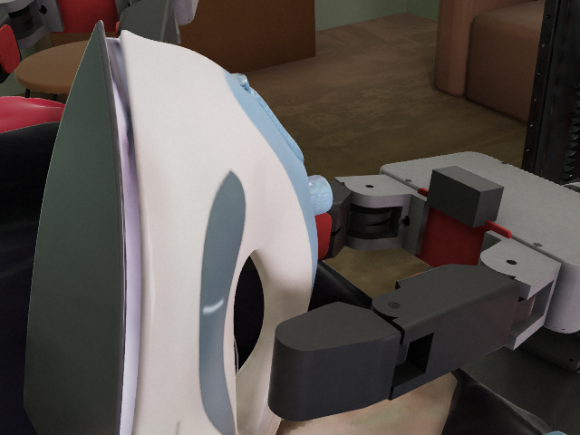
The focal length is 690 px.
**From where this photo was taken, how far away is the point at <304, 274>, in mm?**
360 mm

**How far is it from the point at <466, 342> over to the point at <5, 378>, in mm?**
301 mm

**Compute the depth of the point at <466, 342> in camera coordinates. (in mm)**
352 mm

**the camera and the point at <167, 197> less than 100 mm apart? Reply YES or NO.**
NO

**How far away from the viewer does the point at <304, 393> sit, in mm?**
302 mm

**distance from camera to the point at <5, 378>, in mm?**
459 mm

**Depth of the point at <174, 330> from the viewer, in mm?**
276 mm

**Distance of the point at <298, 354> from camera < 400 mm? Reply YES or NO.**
YES

